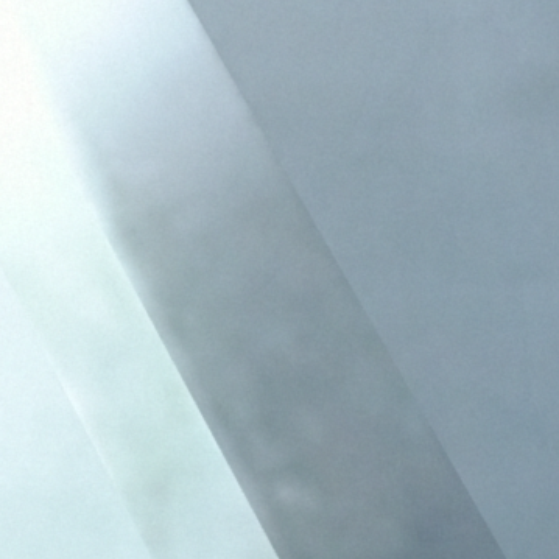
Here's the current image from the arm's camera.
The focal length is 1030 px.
Question: Can you tell how far the surface at (33, 142) is from the camera?
Answer: 0.149 m.

Question: How far into the scene is the surface at (24, 41), counting from the camera?
Answer: 0.152 m.

Question: Check whether the distance from the camera to the surface at (175, 402) exceeds 0.11 m. (Y/N)
Answer: Y.

Question: Let me know the depth of the surface at (19, 492).
Answer: 0.136 m.

Question: What's the depth to the surface at (145, 109)?
Answer: 0.152 m.

Question: Straight-line distance, the surface at (352, 472) to the surface at (145, 109)?
Answer: 0.060 m.

Question: What's the camera depth reading for the surface at (352, 472)?
Answer: 0.142 m.

